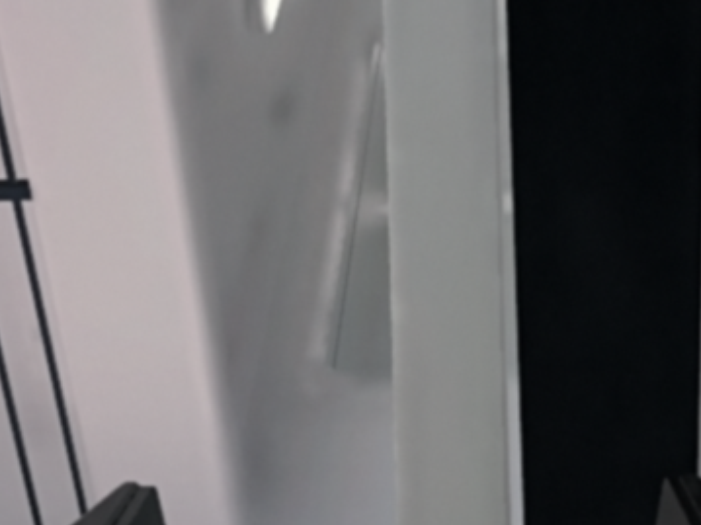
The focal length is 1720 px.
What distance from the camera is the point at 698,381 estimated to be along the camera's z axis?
0.677 ft

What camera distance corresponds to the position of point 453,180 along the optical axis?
14.1 centimetres

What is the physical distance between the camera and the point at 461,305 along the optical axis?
0.14m

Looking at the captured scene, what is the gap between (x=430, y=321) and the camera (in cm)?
14.2

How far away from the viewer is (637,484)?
21.5cm

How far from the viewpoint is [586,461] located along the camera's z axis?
213 mm
